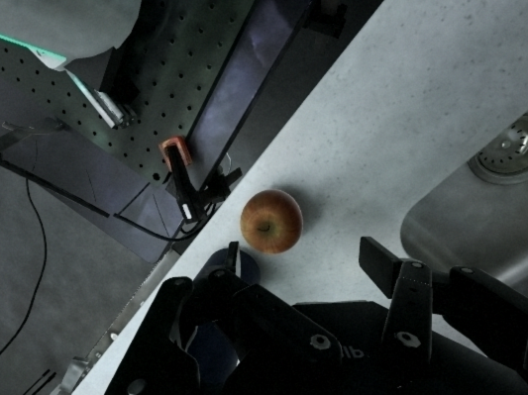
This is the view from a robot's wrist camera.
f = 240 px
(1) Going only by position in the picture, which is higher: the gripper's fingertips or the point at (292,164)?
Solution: the point at (292,164)
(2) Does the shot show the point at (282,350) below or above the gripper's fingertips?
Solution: below
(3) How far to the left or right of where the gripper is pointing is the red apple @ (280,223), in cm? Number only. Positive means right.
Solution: -0.6
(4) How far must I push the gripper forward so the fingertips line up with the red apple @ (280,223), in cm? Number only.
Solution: 4.5
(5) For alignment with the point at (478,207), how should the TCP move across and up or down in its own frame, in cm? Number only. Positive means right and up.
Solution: (31.0, -2.4)
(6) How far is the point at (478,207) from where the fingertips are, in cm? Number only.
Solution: 36.1
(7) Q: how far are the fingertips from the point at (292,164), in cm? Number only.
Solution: 10.5
